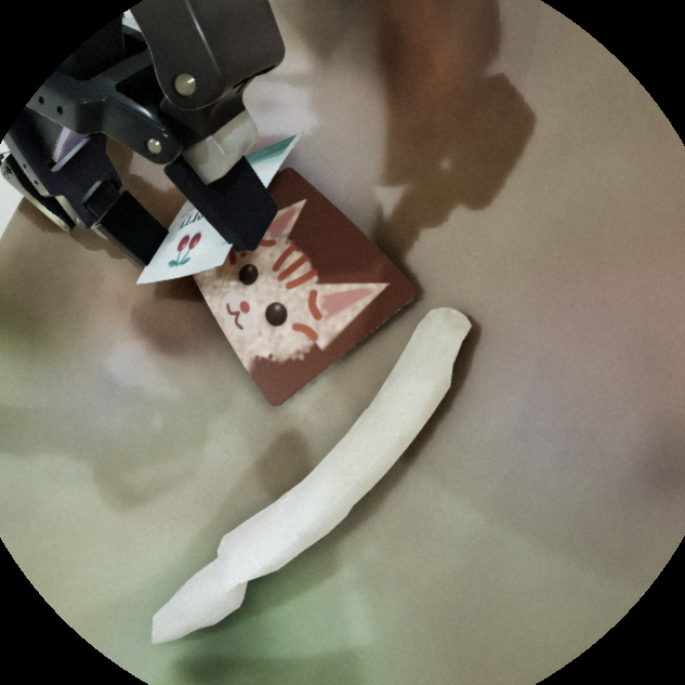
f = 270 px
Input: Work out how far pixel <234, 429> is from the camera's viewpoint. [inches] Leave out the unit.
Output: 4
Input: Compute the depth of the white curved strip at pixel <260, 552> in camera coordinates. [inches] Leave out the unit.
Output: 2
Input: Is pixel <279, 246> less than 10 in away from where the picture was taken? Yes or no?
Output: yes
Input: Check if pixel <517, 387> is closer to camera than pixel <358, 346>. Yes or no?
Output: yes
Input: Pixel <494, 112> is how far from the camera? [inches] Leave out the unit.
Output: 3
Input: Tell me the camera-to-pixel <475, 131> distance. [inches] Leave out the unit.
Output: 3
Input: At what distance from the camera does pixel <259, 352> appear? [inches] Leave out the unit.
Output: 5
